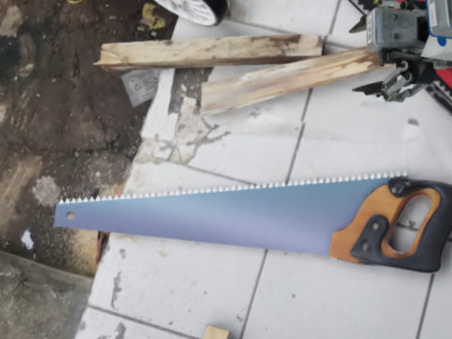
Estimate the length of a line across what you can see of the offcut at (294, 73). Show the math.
Physical size ~ 3.6 cm
Edges: (292, 62), (299, 90)
Apparent size = sqrt((299 - 292)**2 + (90 - 62)**2) = 29 px
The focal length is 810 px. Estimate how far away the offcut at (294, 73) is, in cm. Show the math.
Depth = focal length * physical size / apparent size = 810 * 3.6 / 29 = 100.6 cm
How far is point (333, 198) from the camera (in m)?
0.986
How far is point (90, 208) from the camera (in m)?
1.016
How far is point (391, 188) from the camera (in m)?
0.967
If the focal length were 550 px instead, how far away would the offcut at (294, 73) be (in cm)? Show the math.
Depth = focal length * physical size / apparent size = 550 * 3.6 / 29 = 68.3 cm
